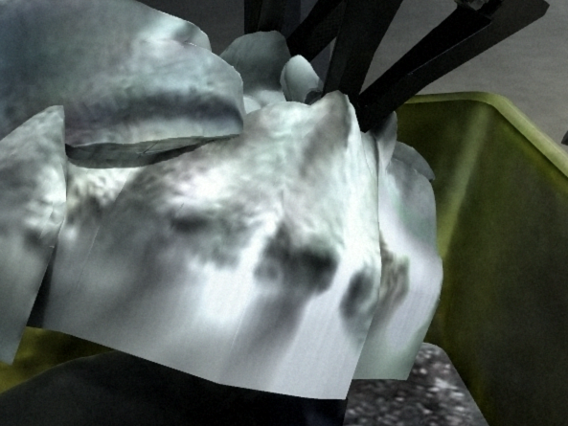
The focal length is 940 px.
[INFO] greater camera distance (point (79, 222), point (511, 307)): Point (511, 307)
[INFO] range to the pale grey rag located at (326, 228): 28.4cm
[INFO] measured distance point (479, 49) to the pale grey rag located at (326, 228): 8.1cm
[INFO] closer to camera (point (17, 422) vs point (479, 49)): Point (479, 49)
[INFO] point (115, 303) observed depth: 26.9cm
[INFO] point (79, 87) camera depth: 26.7cm
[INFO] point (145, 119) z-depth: 26.8cm
